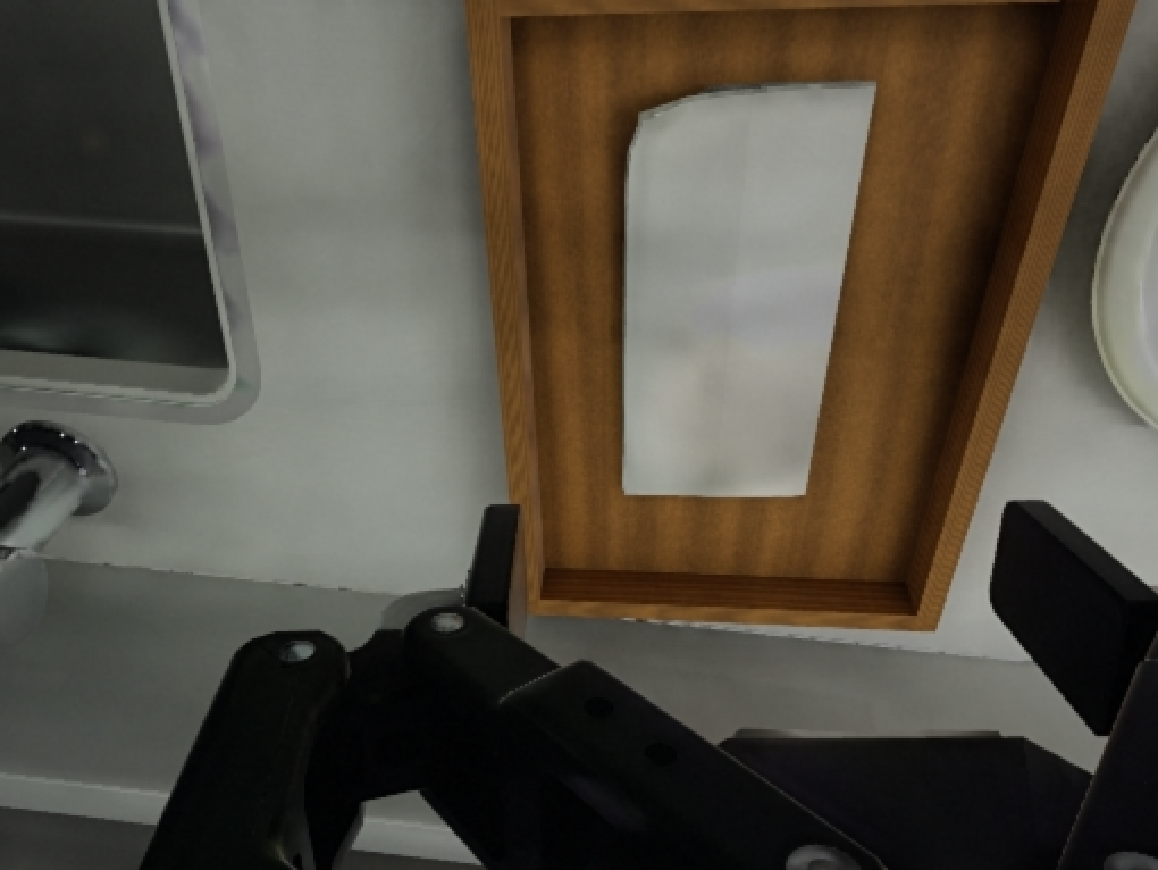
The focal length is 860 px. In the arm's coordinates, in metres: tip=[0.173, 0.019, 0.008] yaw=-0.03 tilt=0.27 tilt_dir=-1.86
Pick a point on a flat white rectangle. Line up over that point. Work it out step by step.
Flat white rectangle: pixel (745, 369)
Where the gripper would land: (716, 291)
Gap right in the image ≈ 0.012 m
Gap up in the image ≈ -0.026 m
Image right, in the arm's axes = (cos(yaw), sin(yaw)) = (cos(-0.03), sin(-0.03)) = (1.000, -0.030)
Image up, in the arm's axes = (-sin(yaw), cos(yaw)) = (0.030, 1.000)
Move = gap right × image right + gap up × image up = 0.012 × (1.000, -0.030) + (-0.026) × (0.030, 1.000) = (0.011, -0.026) m
Goal = tip + move = (0.173, 0.019) + (0.011, -0.026) = (0.184, -0.007) m
Distance to move = √(0.011² + (-0.026)²) = 0.028 m
Lined up already (within 0.02 m)? 0.028 ≥ 0.02, so no
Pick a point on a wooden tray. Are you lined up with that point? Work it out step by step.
Wooden tray: pixel (1004, 339)
Where the gripper would land: (716, 291)
Gap right in the image ≈ 0.079 m
Gap up in the image ≈ -0.007 m
Image right, in the arm's axes = (cos(yaw), sin(yaw)) = (cos(-0.03), sin(-0.03)) = (1.000, -0.030)
Image up, in the arm's axes = (-sin(yaw), cos(yaw)) = (0.030, 1.000)
Move = gap right × image right + gap up × image up = 0.079 × (1.000, -0.030) + (-0.007) × (0.030, 1.000) = (0.079, -0.009) m
Goal = tip + move = (0.173, 0.019) + (0.079, -0.009) = (0.252, 0.010) m
Distance to move = √(0.079² + (-0.009)²) = 0.080 m
Lined up (within 0.02 m)? 0.080 ≥ 0.02, so no
